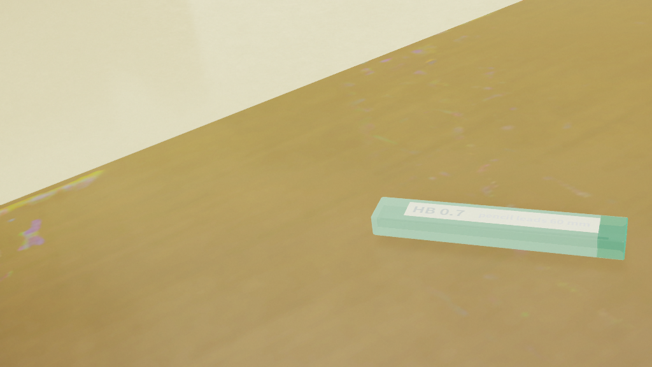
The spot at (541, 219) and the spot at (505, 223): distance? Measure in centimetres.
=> 1 cm
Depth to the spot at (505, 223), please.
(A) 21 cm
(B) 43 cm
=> A
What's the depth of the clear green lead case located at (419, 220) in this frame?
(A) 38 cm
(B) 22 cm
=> B
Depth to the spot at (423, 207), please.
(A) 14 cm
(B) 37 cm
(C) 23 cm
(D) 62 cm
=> C
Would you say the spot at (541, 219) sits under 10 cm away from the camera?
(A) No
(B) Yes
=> A
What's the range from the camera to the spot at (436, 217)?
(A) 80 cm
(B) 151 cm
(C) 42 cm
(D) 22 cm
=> D
